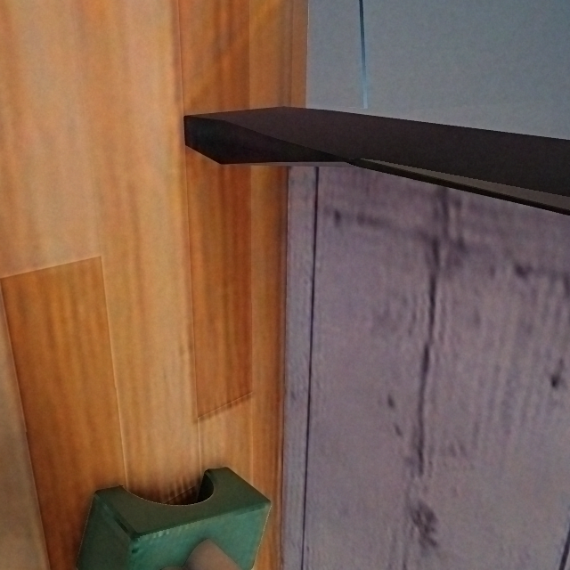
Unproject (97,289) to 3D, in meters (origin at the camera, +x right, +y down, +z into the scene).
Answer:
(-0.057, 0.001, 0.172)

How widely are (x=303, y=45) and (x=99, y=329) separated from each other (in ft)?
0.396

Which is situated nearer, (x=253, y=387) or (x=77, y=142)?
(x=77, y=142)

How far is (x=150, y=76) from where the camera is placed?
16.5cm

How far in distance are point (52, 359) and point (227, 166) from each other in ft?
0.275

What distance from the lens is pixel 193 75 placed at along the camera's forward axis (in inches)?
6.87

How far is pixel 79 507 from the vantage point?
0.190 metres

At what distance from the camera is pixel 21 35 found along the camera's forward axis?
0.139m

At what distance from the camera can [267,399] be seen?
9.57 inches

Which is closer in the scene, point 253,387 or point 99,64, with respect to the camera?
point 99,64

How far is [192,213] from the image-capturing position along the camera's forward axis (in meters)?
0.189

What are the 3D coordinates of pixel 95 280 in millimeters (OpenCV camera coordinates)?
(-57, -1, 171)

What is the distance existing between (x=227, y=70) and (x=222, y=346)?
98 mm

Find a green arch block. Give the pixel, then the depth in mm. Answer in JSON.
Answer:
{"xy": [111, 537], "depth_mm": 181}

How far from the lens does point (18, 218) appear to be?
150 millimetres

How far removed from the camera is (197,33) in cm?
17.1

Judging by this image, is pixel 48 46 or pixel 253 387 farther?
pixel 253 387
